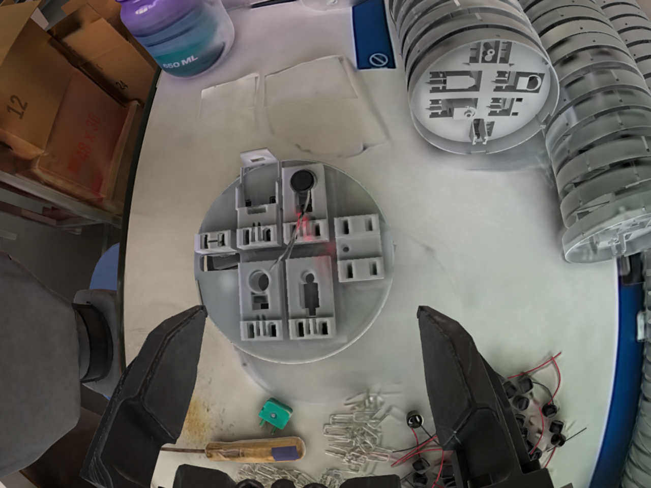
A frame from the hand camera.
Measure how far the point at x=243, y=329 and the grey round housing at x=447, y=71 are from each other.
19 centimeters
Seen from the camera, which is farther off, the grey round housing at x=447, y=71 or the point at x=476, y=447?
the grey round housing at x=447, y=71
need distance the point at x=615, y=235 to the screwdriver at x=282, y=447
28 centimeters
